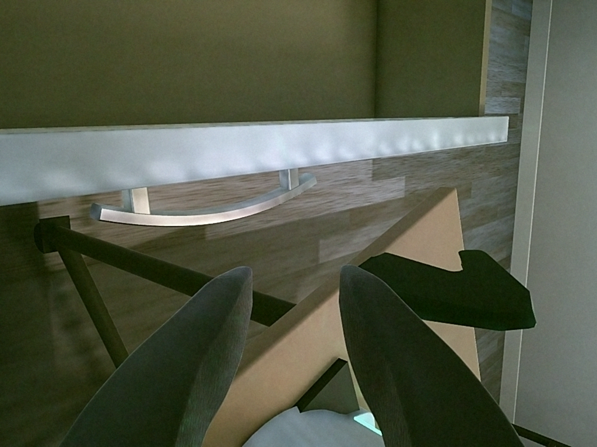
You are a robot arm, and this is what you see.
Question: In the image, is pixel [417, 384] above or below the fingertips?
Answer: Below

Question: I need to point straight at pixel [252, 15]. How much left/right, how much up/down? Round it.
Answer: Left 3 cm, then up 9 cm

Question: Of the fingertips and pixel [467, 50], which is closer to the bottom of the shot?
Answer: The fingertips

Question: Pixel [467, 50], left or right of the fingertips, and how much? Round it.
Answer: Right 13 cm

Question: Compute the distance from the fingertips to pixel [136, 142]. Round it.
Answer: Around 7 cm

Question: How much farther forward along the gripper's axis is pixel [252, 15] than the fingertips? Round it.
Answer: Around 21 cm

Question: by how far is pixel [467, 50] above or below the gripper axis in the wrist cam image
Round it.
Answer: Up 6 cm

